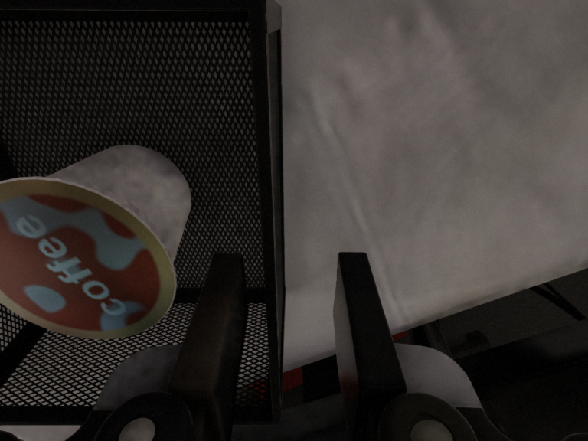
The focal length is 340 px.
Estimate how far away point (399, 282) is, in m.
0.15
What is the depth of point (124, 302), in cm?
8.9
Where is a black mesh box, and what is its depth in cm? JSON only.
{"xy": [21, 345], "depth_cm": 12.5}
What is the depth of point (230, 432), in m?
0.07
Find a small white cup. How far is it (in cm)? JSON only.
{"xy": [83, 245], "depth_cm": 8.0}
